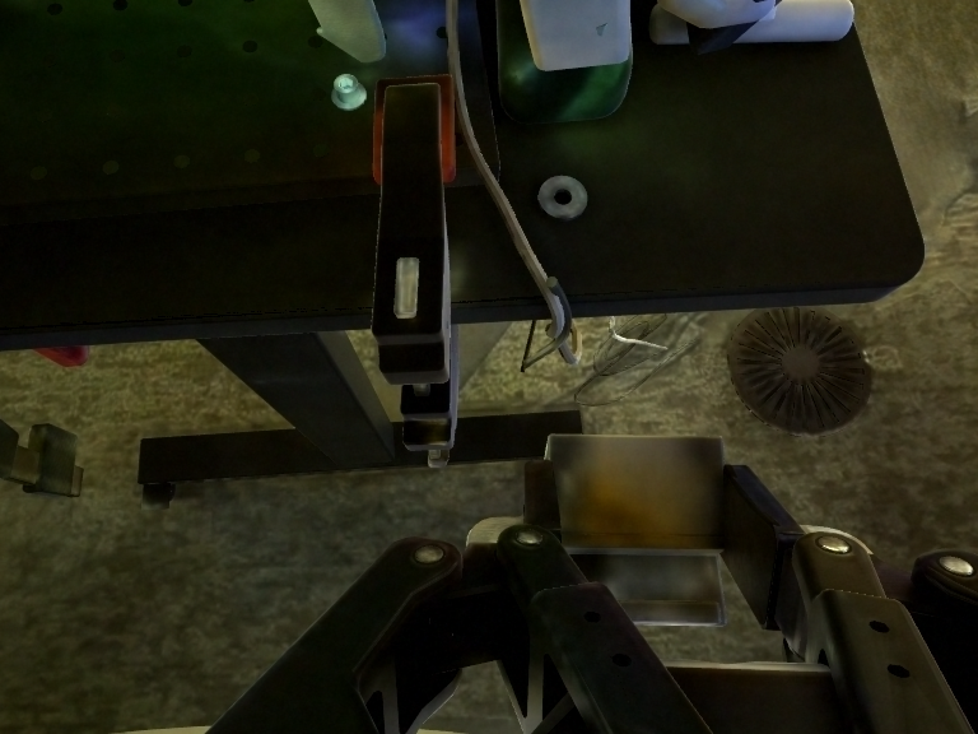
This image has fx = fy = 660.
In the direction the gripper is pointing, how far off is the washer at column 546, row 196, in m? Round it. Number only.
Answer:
0.11
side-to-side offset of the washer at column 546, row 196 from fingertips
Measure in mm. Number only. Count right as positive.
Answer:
-16
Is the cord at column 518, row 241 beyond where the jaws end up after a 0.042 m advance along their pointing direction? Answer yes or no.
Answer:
Yes.
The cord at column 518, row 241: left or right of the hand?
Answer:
left
